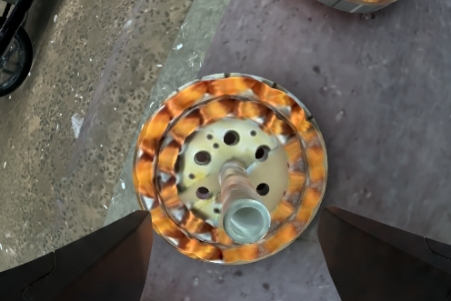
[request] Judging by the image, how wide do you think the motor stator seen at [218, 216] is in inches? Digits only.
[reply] 4.8
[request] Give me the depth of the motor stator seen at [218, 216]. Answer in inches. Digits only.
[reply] 6.4
